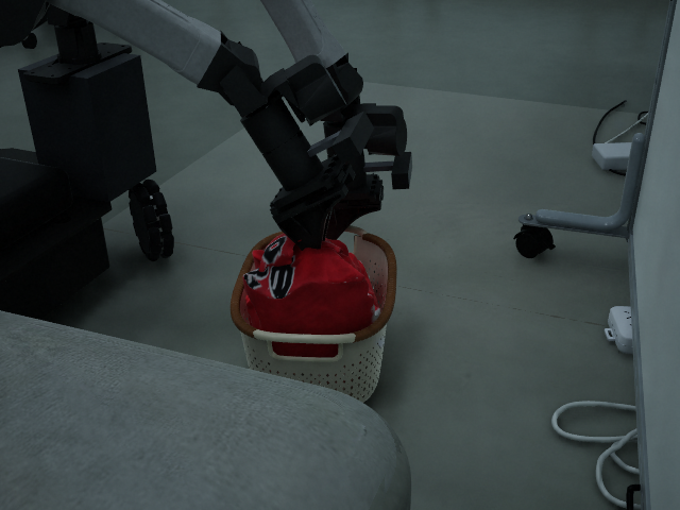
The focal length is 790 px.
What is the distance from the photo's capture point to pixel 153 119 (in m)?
2.18

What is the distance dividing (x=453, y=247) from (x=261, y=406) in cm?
99.1

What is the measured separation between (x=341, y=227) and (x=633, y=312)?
46.8cm

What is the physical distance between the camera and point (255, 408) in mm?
589

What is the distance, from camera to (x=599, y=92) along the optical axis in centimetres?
232.7

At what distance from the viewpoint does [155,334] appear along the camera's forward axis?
1295 mm

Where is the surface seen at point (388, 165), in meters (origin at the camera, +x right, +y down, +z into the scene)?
(0.074, -0.137, 1.210)

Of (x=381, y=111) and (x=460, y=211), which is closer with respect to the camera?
(x=381, y=111)

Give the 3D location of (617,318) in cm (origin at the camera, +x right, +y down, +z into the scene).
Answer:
(44.3, 10.1, 126.1)

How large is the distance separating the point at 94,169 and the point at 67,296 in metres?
0.22

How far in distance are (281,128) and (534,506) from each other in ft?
1.82

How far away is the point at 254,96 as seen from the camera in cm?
90.5

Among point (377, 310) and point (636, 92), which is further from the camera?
point (636, 92)

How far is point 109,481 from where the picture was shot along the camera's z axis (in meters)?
0.51

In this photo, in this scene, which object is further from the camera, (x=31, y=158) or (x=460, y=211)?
(x=460, y=211)

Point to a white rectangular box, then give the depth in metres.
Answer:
(605, 155), 1.824 metres

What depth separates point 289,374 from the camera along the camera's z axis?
1071 mm

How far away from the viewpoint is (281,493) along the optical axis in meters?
0.52
